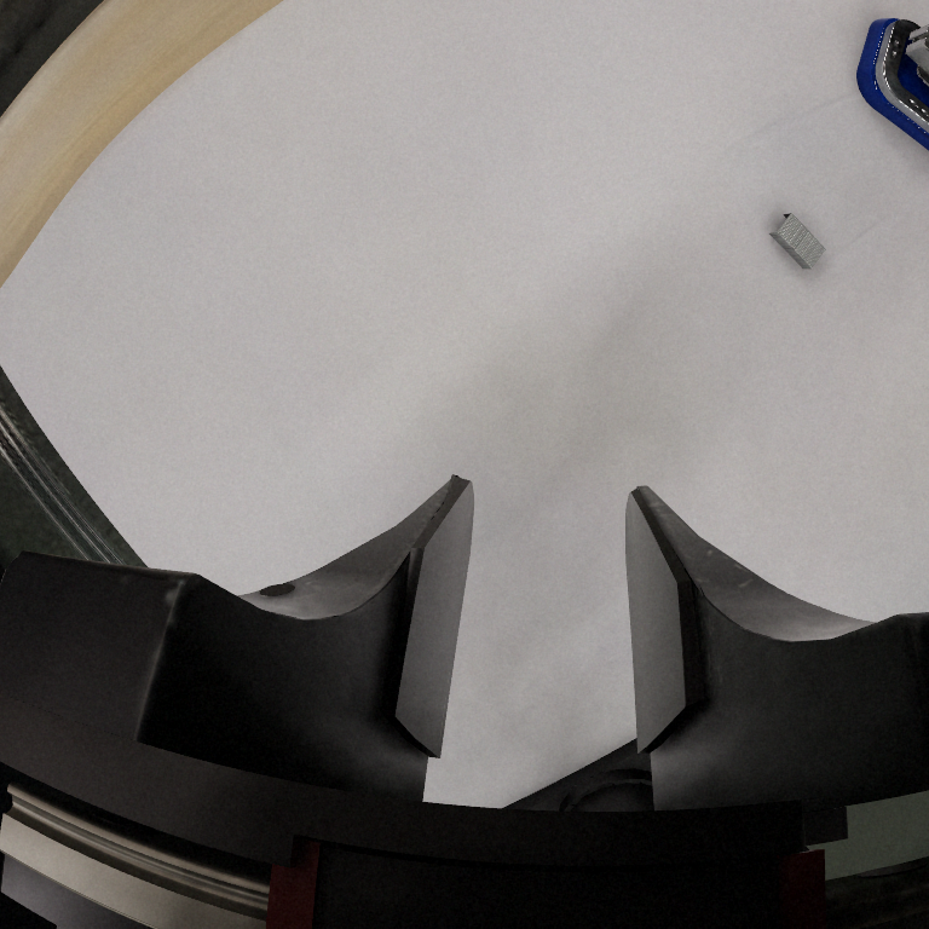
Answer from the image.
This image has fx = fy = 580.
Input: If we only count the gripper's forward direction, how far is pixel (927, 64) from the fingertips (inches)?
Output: 7.2
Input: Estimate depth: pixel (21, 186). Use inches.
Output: 8.2
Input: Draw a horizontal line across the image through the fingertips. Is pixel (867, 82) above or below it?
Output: Above.
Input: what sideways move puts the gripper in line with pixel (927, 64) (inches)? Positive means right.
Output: +6.7
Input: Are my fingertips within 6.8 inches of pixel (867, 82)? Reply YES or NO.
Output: NO.
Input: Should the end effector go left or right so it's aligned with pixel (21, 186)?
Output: left
